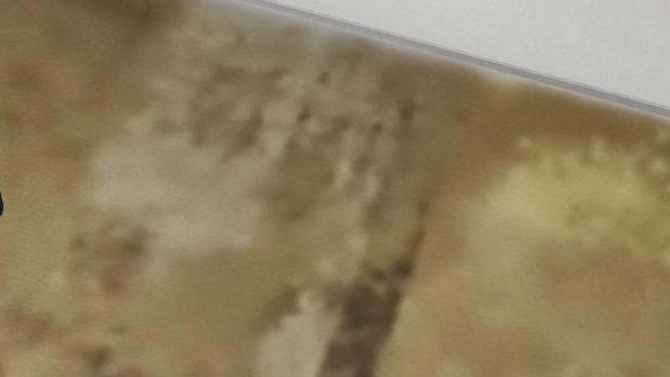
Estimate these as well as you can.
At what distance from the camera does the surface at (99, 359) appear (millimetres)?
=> 708 millimetres
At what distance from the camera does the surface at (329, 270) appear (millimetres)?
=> 727 millimetres
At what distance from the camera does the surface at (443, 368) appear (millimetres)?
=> 686 millimetres
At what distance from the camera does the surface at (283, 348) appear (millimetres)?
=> 702 millimetres
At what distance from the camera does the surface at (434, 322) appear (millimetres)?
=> 702 millimetres
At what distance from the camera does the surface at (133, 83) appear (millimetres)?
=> 819 millimetres
